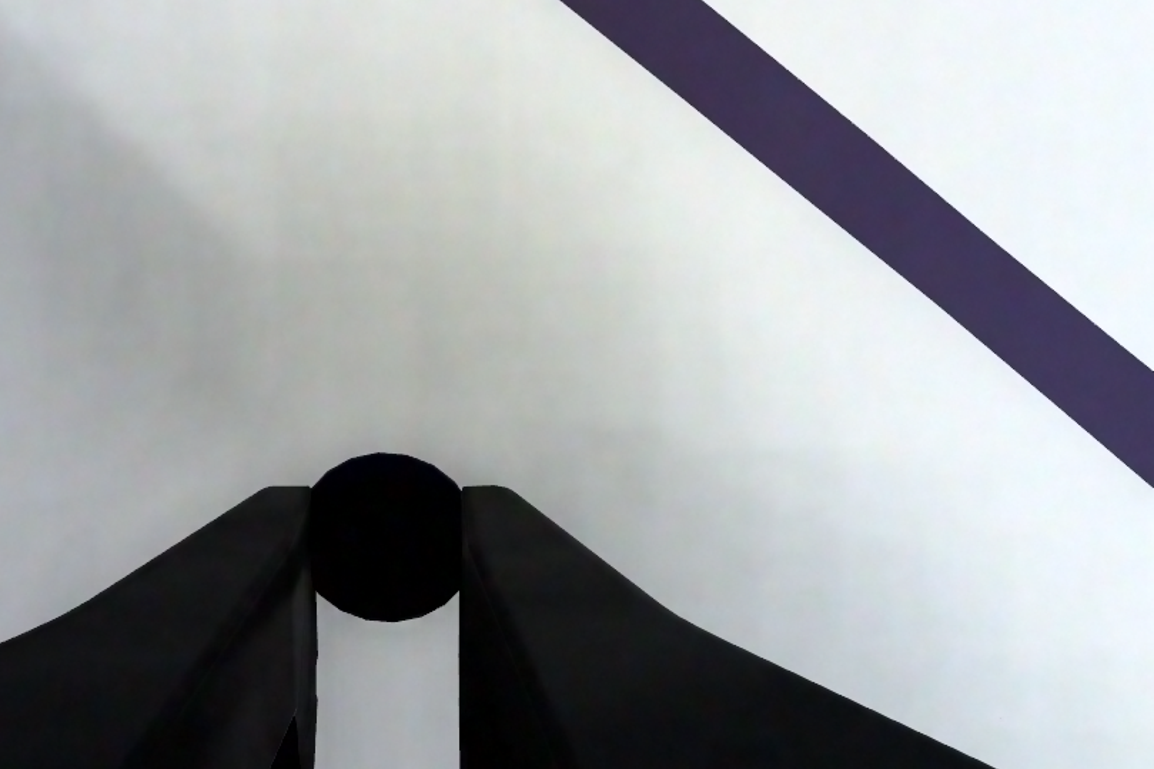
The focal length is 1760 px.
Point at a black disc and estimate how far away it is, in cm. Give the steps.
Position in the image: (397, 525)
Edge pixels: (385, 452), (385, 622)
Apparent span = 622 - 452 = 170 px
Physical span ~ 1.0 cm
Depth = focal length * physical span / apparent span = 1760 * 1.0 / 170 = 10.4 cm
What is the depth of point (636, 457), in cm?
13.4
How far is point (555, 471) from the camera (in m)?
0.134
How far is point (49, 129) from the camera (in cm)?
12.7
